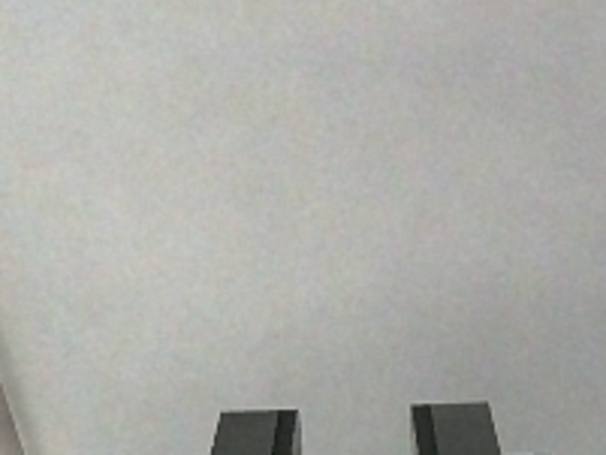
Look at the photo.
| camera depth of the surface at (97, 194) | 21.6 cm. |
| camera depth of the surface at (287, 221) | 21.7 cm. |
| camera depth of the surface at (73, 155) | 21.4 cm. |
